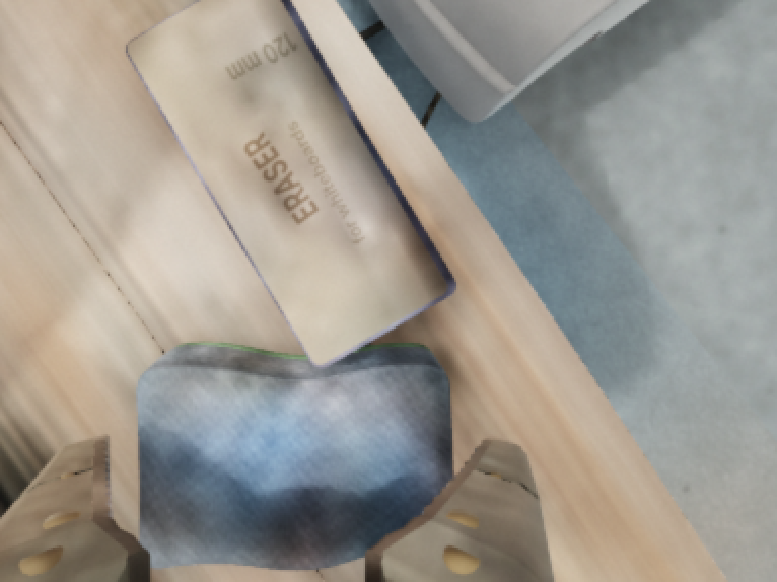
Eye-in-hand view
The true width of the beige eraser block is 2.2 inches.
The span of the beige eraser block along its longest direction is 5.0 inches.
